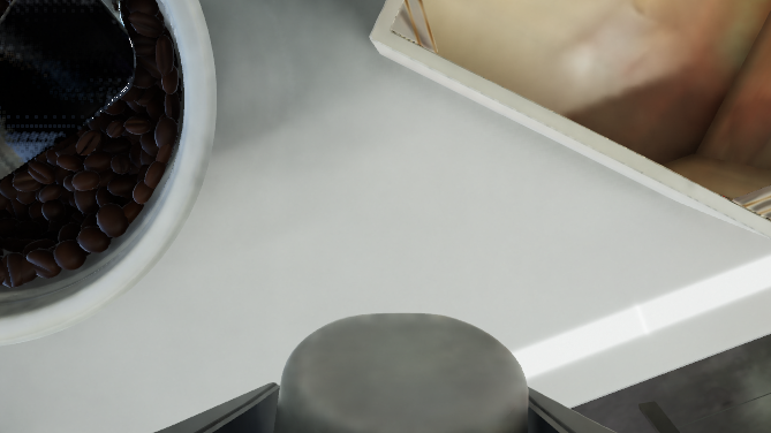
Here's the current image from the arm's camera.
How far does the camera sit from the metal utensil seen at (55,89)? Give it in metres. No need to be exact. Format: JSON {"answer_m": 0.18}
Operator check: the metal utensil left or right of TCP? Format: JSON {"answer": "left"}
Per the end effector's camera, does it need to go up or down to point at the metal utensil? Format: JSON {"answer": "up"}
